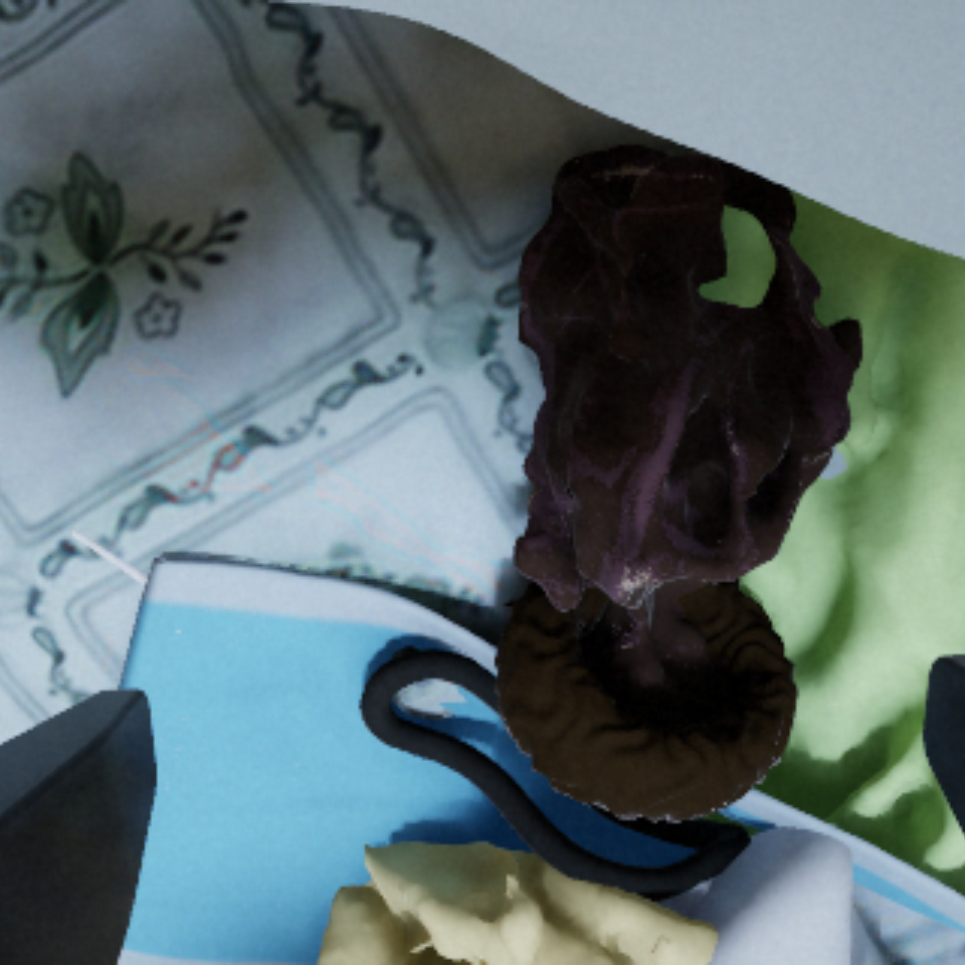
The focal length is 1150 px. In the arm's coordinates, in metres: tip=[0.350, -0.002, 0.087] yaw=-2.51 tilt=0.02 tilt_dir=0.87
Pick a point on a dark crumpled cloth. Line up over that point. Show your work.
Dark crumpled cloth: at (640, 514)
Going straight down, the gripper lands at: (480, 440)
Offset right in the image ≈ 0.020 m
Offset up in the image ≈ 0.003 m
Image right, in the arm's axes = (cos(yaw), sin(yaw)) = (cos(-2.51), sin(-2.51)) = (-0.807, -0.590)
Image up, in the arm's axes = (-sin(yaw), cos(yaw)) = (0.590, -0.807)
Move = offset right × image right + offset up × image up = 0.020 × (-0.807, -0.590) + 0.003 × (0.590, -0.807) = (-0.014, -0.014) m
New position = tip + move = (0.350, -0.002) + (-0.014, -0.014) = (0.336, -0.016) m
Distance to move = √((-0.014)² + (-0.014)²) = 0.01980 m
Lined up to begin with (within 0.02 m)? 0.01980 < 0.02, so yes
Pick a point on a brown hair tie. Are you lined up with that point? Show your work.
Brown hair tie: at (568, 734)
Going straight down, the gripper lands at: (480, 440)
Offset right in the image ≈ 0.011 m
Offset up in the image ≈ -0.040 m
Image right, in the arm's axes = (cos(yaw), sin(yaw)) = (cos(-2.51), sin(-2.51)) = (-0.807, -0.590)
Image up, in the arm's axes = (-sin(yaw), cos(yaw)) = (0.590, -0.807)
Move = offset right × image right + offset up × image up = 0.011 × (-0.807, -0.590) + (-0.040) × (0.590, -0.807) = (-0.032, 0.026) m
New position = tip + move = (0.350, -0.002) + (-0.032, 0.026) = (0.318, 0.024) m
Distance to move = √((-0.032)² + 0.026²) = 0.041 m
Lined up (within 0.02 m)? 0.041 ≥ 0.02, so no
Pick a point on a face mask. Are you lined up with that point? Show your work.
Face mask: at (812, 885)
Going straight down, the gripper lands at: (480, 440)
Offset right in the image ≈ 0.054 m
Offset up in the image ≈ -0.070 m
Image right, in the arm's axes = (cos(yaw), sin(yaw)) = (cos(-2.51), sin(-2.51)) = (-0.807, -0.590)
Image up, in the arm's axes = (-sin(yaw), cos(yaw)) = (0.590, -0.807)
Move = offset right × image right + offset up × image up = 0.054 × (-0.807, -0.590) + (-0.070) × (0.590, -0.807) = (-0.085, 0.025) m
New position = tip + move = (0.350, -0.002) + (-0.085, 0.025) = (0.265, 0.023) m
Distance to move = √((-0.085)² + 0.025²) = 0.089 m
Lined up (within 0.02 m)? 0.089 ≥ 0.02, so no
